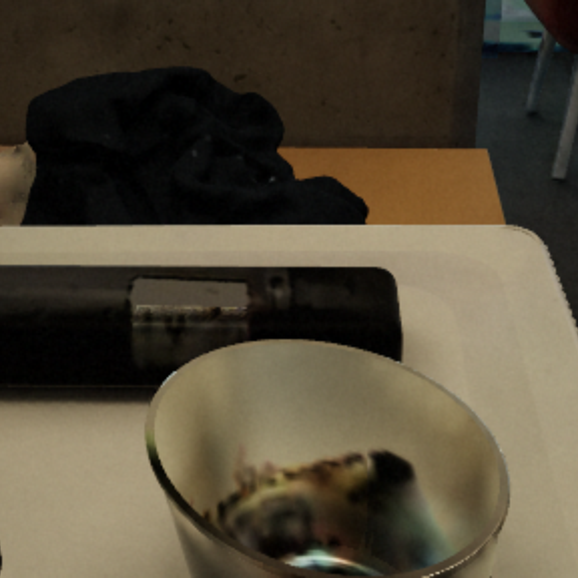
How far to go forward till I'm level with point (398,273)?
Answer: 232 millimeters.
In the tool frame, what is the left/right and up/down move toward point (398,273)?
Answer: 29 millimeters right; 96 millimeters down.
